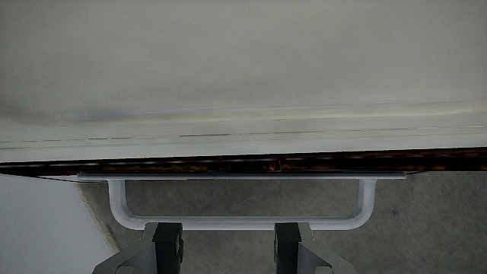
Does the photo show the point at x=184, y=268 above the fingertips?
Nope.

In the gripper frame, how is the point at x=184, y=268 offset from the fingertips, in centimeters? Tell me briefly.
Shift 5.2 centimeters left, 16.4 centimeters down and 19.5 centimeters forward.

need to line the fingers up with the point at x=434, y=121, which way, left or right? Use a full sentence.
To bring the tool in line with the point at x=434, y=121, nudge it right.

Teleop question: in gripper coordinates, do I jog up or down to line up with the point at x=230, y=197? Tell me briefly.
Go down.

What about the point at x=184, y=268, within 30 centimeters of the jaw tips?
yep

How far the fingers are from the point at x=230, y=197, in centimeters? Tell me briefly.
The point at x=230, y=197 sits 25.1 centimeters from the gripper's fingertips.

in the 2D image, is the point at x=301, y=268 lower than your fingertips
Yep.

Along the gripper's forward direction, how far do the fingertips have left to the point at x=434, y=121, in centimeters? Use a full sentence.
Along the gripper's pointing direction, the point at x=434, y=121 lies ahead of the fingertips by 1.4 centimeters.

